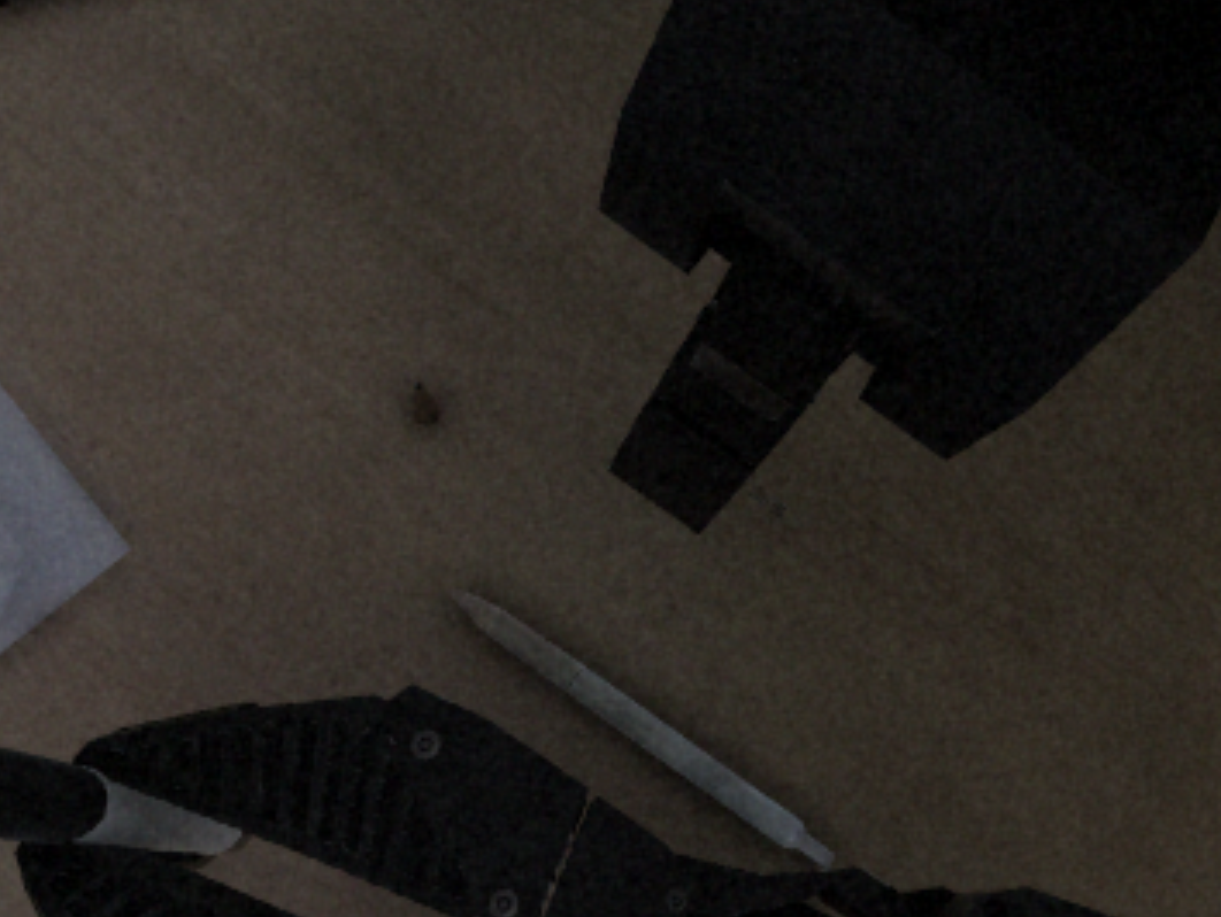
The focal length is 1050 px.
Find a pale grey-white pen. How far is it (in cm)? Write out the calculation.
Pixel: (584, 691)
Opposite edges: (448, 588), (830, 861)
Size in pixels = sqrt((830 - 448)^2 + (861 - 588)^2) = 470 px
Actual size ≈ 13.7 cm
Depth = focal length * actual size / size in pixels = 1050 * 13.7 / 470 = 30.6 cm
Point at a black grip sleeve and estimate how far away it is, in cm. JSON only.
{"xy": [15, 794], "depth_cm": 13.1}
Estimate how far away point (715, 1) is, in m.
0.100
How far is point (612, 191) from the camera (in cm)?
12.5
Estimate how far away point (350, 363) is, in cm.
34.1
